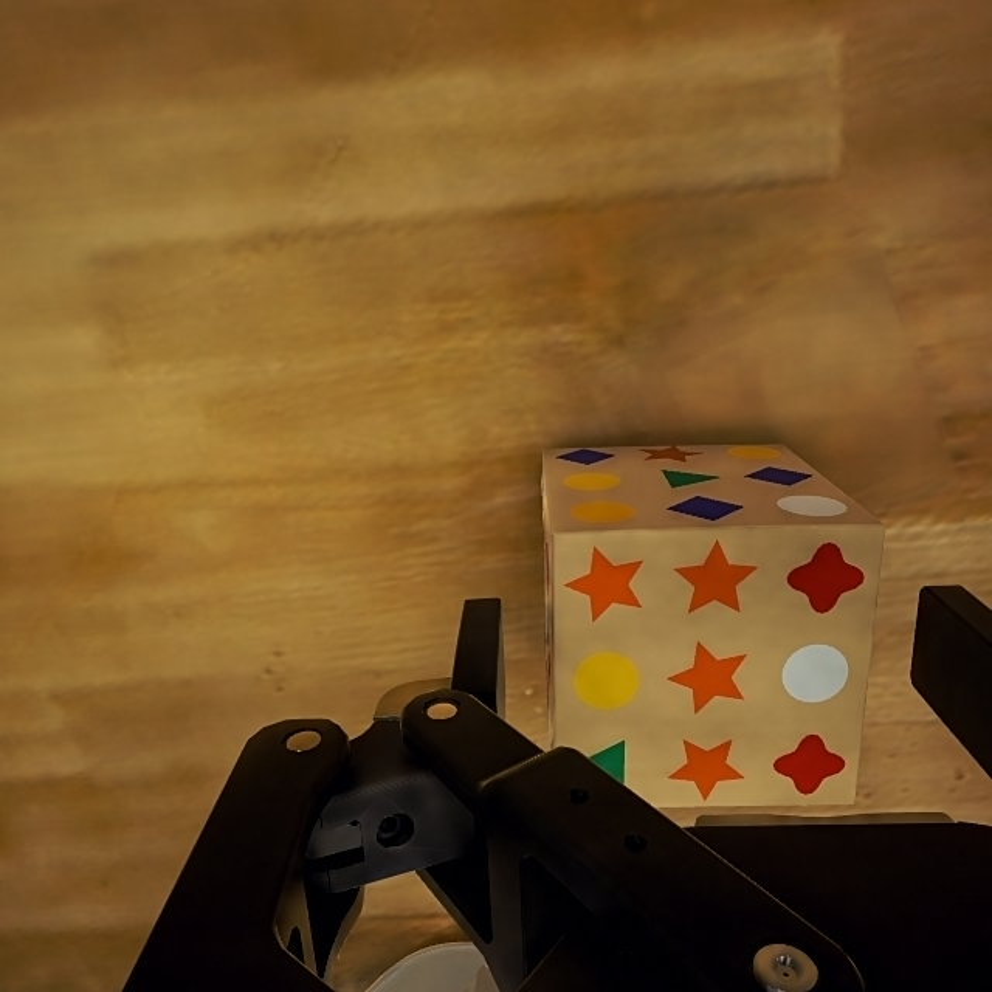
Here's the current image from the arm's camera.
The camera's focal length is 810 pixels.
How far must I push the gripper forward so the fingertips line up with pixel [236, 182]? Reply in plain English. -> Looks like 3.2 centimeters.
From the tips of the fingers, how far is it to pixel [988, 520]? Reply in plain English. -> Around 8.3 centimeters, I'd say.
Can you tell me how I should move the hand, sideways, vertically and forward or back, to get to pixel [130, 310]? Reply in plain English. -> It's 12.6 centimeters to the left, 5.8 centimeters up and 3.2 centimeters forward.
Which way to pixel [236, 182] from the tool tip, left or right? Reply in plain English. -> I'm going with left.
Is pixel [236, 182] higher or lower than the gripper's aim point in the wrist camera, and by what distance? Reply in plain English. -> You need 8.6 centimeters up.
